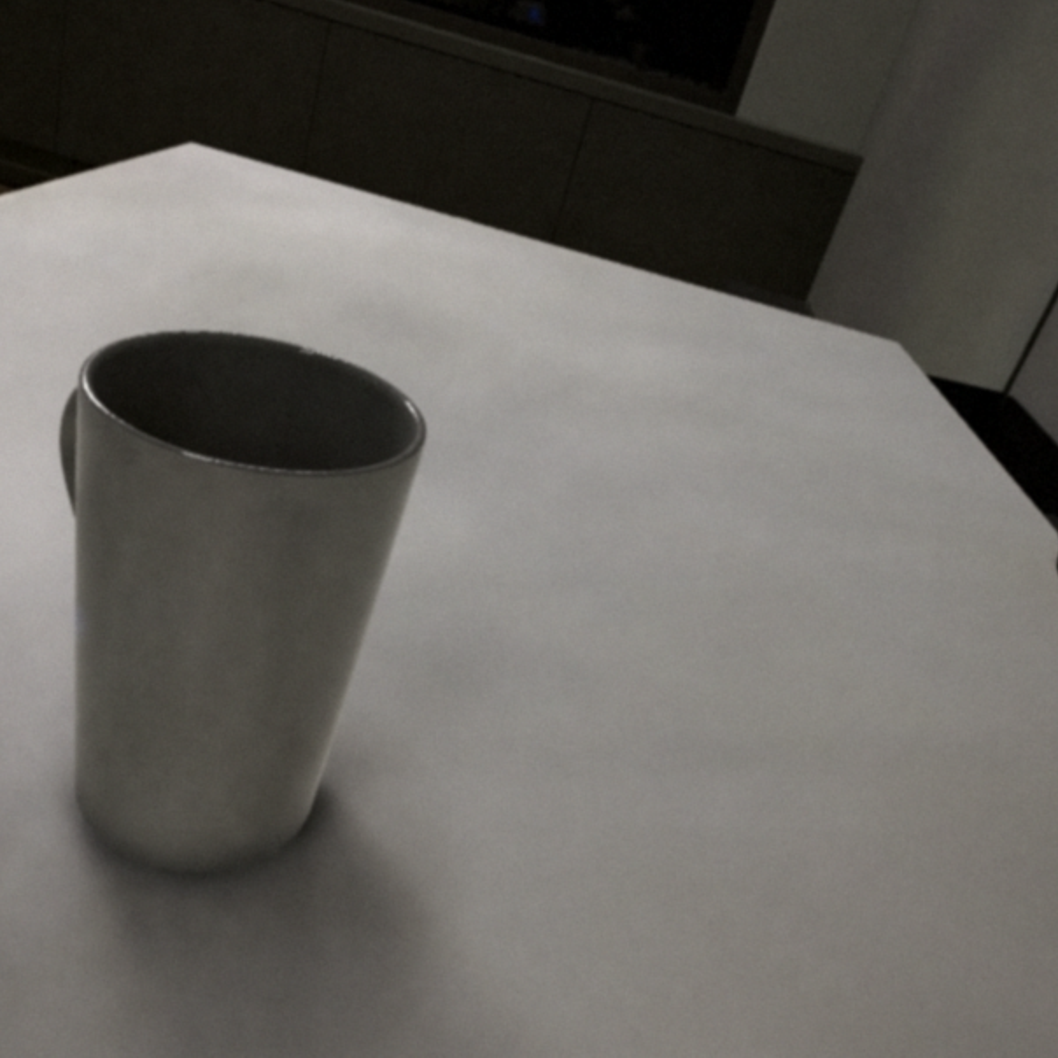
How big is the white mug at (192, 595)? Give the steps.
Physical size ≈ 14.6 cm
Edges: (114, 849), (272, 338)
Apparent size = √((272 - 114)² + (849 - 338)²) = 535 px
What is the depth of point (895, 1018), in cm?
29.9
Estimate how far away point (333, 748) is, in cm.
34.0
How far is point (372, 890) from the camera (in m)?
0.293
